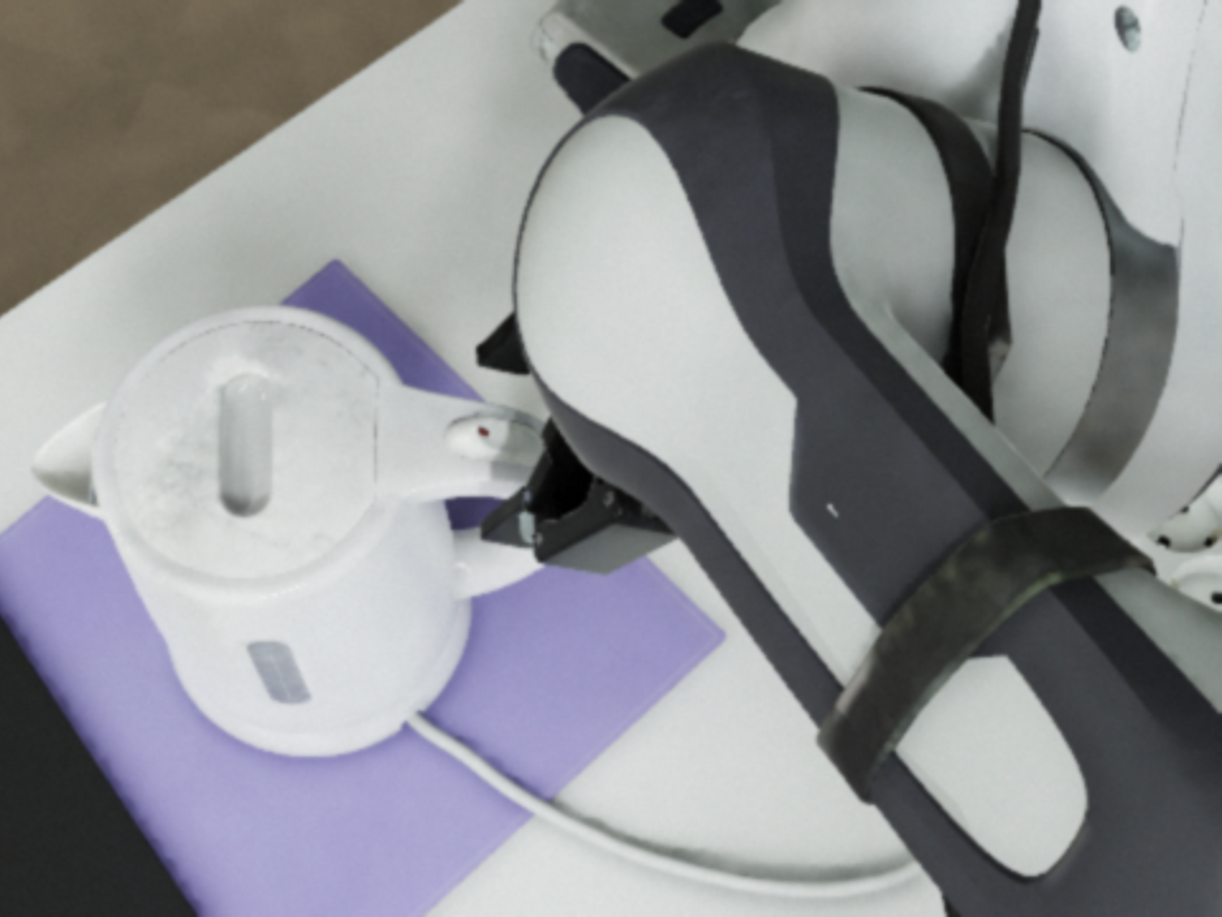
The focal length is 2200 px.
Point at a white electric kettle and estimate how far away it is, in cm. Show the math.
Location: (342, 543)
Edges: (159, 629), (425, 390)
Size in the image = sqrt((425 - 159)^2 + (629 - 390)^2) = 358 px
True size: about 14.1 cm
Distance = focal length * true size / size in the image = 2200 * 14.1 / 358 = 86.6 cm
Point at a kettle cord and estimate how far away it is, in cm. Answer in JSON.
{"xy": [711, 877], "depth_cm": 90.0}
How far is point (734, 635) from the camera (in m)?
0.953
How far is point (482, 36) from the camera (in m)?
1.092
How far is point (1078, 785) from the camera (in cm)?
36.3
